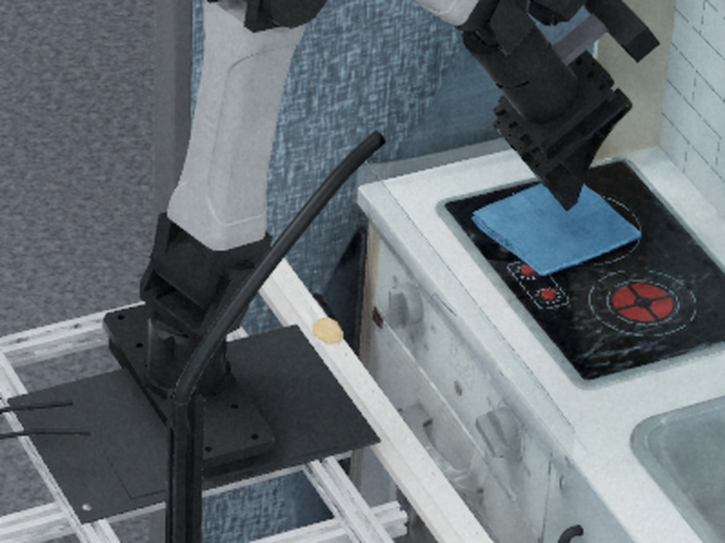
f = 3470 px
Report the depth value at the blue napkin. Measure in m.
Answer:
3.01
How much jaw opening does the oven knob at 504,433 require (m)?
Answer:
0.03
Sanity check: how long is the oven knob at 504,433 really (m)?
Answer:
0.04
